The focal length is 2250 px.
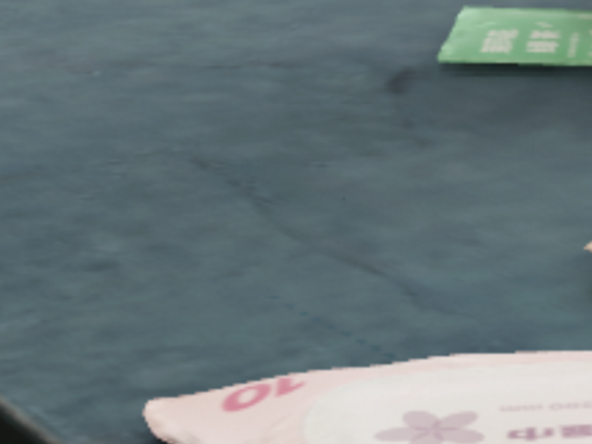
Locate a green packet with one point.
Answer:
(486,26)

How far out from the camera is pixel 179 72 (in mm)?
900

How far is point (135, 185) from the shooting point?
30.07 inches

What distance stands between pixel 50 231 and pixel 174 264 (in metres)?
0.05

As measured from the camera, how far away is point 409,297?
657mm

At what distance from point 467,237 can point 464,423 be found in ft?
0.60

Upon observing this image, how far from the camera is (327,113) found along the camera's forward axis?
0.84 m

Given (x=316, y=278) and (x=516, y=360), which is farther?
(x=316, y=278)

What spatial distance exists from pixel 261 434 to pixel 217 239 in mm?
174

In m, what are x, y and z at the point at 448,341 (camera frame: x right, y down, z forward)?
(0.042, 0.033, 0.625)

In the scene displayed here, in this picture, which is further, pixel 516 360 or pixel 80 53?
pixel 80 53

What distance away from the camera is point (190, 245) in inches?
27.75

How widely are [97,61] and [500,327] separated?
331mm

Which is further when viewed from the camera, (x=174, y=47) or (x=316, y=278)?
(x=174, y=47)

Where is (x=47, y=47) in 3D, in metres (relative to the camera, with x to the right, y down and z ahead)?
(-0.104, -0.073, 0.942)

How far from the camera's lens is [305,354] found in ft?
2.03

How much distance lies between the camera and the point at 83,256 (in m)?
0.70

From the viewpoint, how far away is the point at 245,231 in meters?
0.72
